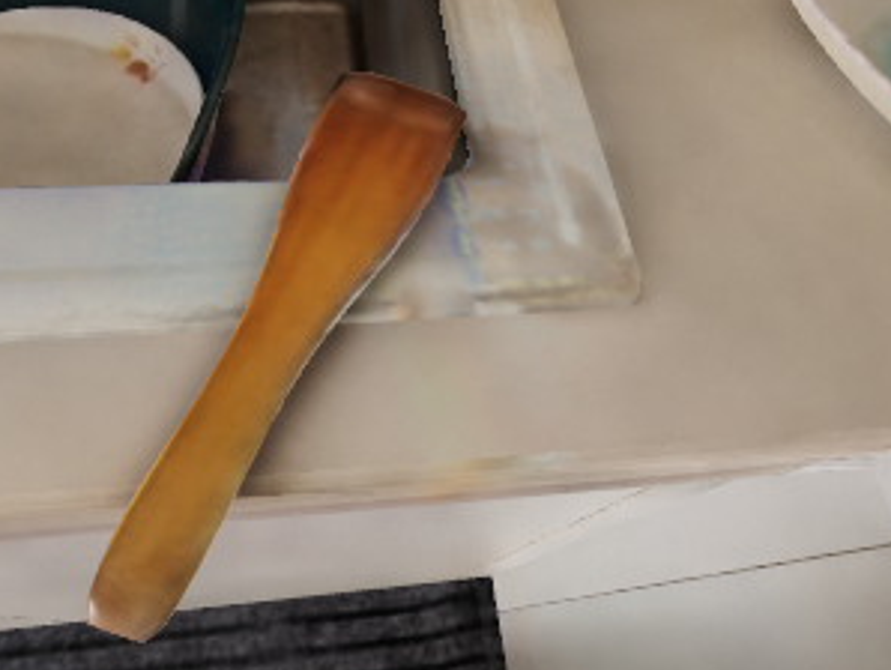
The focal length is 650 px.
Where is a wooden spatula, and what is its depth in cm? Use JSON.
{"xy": [288, 315], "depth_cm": 19.3}
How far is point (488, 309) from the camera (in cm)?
21.2
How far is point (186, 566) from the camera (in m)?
0.16
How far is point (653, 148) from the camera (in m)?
0.26
